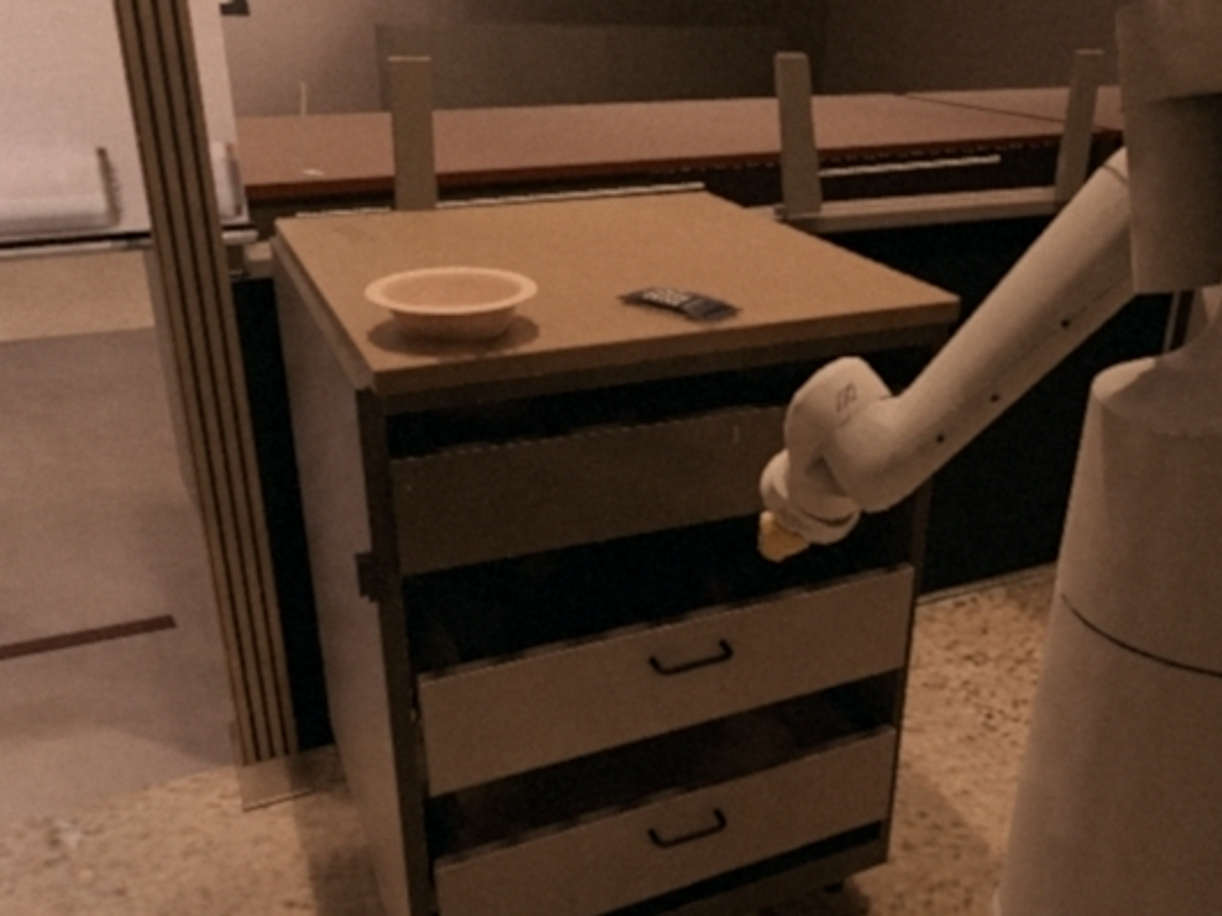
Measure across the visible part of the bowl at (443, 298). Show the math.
Physical size ≈ 12.2 cm
Opposite edges: (377, 304), (515, 304)
Size in pixels = 515 - 377 = 138 px
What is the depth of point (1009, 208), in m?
2.094
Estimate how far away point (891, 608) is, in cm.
138.5
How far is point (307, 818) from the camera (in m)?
1.740
